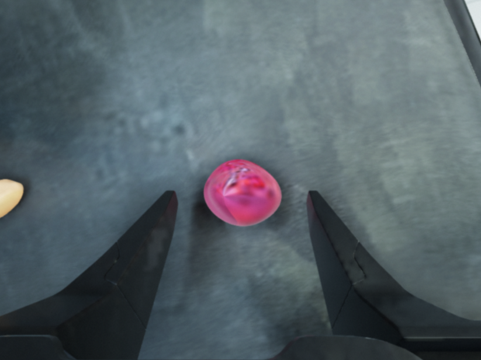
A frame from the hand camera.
Question: Please say if the surface at (293, 171) is on the left or right of the tool.
Answer: From what I can see, right.

Question: Relative to the hand, does the surface at (414, 192) fall on the left or right?
Answer: That's right.

Question: Determine the axial distance between the fingertips and the surface at (293, 171).
Answer: Estimated 2.2 cm.

